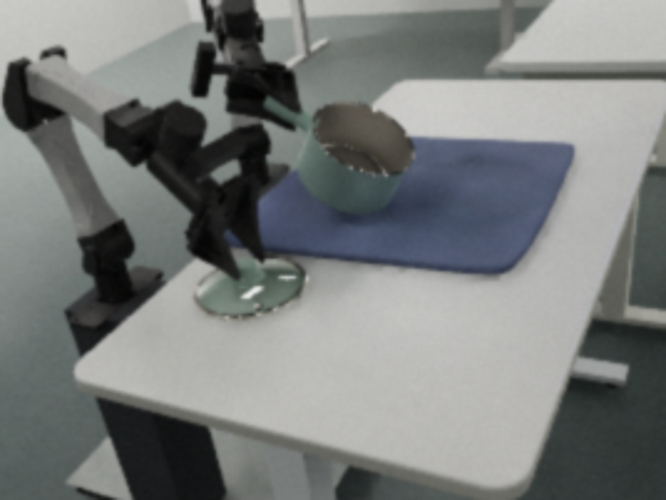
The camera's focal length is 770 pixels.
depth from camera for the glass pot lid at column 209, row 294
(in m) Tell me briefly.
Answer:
1.10 m, roughly.
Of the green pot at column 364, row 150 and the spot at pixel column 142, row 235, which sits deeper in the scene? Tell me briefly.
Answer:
The spot at pixel column 142, row 235 is deeper.
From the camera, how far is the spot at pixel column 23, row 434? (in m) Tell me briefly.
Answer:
2.06 m, roughly.
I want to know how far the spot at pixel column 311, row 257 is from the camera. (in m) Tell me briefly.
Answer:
1.18 m from the camera.
